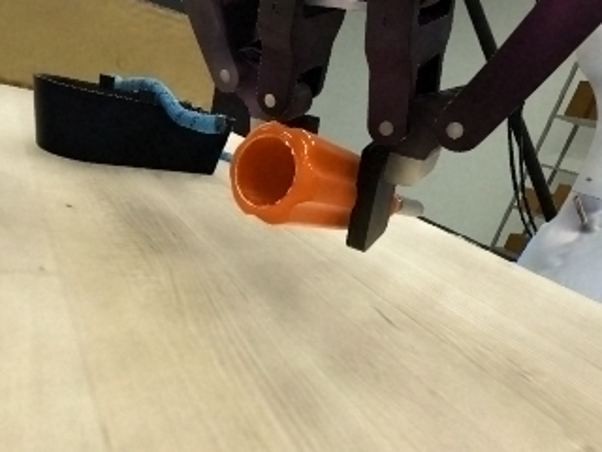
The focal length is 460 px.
<question>Is the gap between the camera and the orange screwdriver at (307, 172) smaller than 7.6 in?</question>
<answer>Yes</answer>
<question>Tell me the distance between the camera and the blue rope at (183, 113). I need it in inches.</question>
<answer>13.8 in</answer>
<question>I want to know how far the black bin at (138, 130) is from the camera. I need it in inches.</question>
<answer>15.4 in</answer>
<question>Camera-to-point at (164, 353) range? I need it in inches.</question>
<answer>6.0 in</answer>
<question>Could you estimate how far the point at (401, 115) is from the camera? I need it in inches.</question>
<answer>5.4 in</answer>
<question>Estimate the camera's range to the point at (488, 377). I need it in inches.</question>
<answer>8.2 in</answer>
<question>Compute the depth of the point at (550, 23) in camera coordinates. I need it in inches.</question>
<answer>4.3 in</answer>
